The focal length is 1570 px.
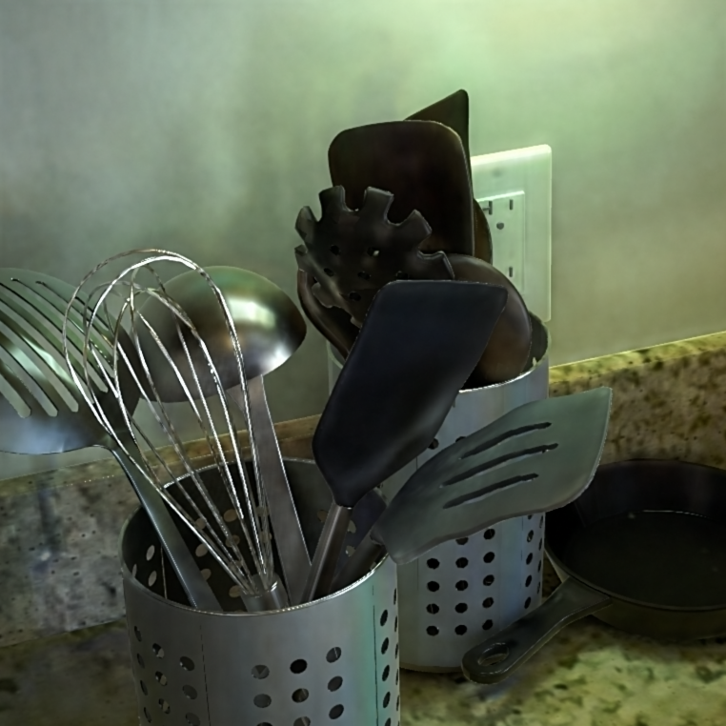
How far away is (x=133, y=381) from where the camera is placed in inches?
28.65

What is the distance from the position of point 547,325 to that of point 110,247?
0.279 meters

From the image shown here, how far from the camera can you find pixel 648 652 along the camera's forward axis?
0.883 metres

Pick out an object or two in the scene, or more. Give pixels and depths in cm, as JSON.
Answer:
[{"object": "slotted spatula", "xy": [574, 440], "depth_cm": 61.7}, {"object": "dark utensil", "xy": [376, 398], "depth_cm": 65.8}, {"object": "slotted spoon", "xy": [18, 430], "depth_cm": 67.1}, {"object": "pasta fork", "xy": [350, 251], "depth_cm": 72.0}, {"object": "wire whisk", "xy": [256, 594], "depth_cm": 72.0}]

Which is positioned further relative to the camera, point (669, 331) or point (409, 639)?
point (669, 331)

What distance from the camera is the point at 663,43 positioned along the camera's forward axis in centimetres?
90.3

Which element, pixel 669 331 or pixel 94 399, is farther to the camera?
pixel 669 331

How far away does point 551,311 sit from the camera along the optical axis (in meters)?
0.958

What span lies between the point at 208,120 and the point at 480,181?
6.44 inches

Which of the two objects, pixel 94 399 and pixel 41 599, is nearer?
pixel 94 399

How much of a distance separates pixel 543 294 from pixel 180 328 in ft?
0.933

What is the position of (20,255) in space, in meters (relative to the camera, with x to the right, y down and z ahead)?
(-0.180, -0.056, 0.825)

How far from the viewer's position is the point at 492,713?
0.841m

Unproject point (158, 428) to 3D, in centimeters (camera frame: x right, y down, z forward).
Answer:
(-11.7, 3.7, 90.0)

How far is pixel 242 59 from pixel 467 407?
0.216m

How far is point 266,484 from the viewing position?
2.399 ft

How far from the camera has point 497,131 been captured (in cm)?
89.1

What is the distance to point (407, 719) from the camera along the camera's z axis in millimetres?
838
